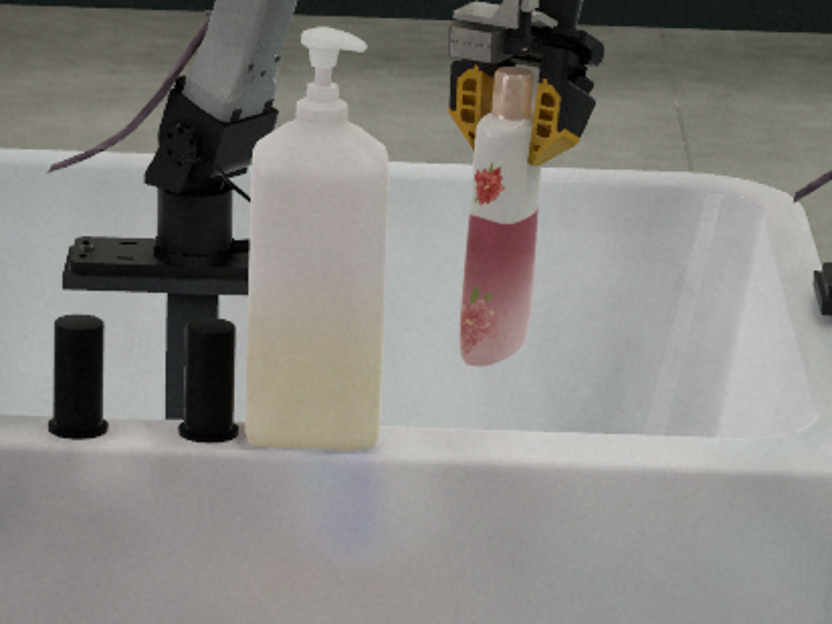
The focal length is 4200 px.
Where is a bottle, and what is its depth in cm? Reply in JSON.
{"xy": [509, 257], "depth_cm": 310.3}
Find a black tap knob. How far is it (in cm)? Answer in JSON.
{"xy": [85, 404], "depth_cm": 309.7}
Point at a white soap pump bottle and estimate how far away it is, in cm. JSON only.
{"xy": [322, 162], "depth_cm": 302.2}
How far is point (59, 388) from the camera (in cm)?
309.7
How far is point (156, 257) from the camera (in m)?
3.424
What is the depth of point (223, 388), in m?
3.097
